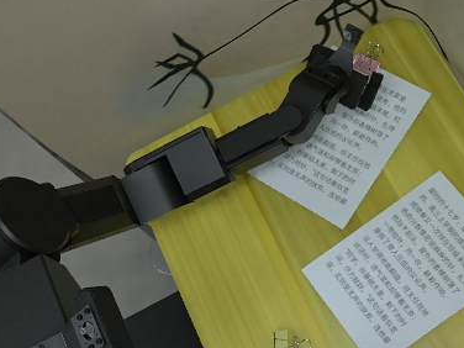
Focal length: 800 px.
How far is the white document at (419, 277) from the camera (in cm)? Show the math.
Real span ≈ 20.5 cm
Opposite edges: (376, 217), (448, 318)
Span in the image = √((448 - 376)² + (318 - 217)²) = 124 px
Depth = focal length · real span / span in the image = 800 · 20.5 / 124 = 132.3 cm
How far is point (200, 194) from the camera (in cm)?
132.8
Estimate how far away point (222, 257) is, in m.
1.45
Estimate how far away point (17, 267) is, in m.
0.99
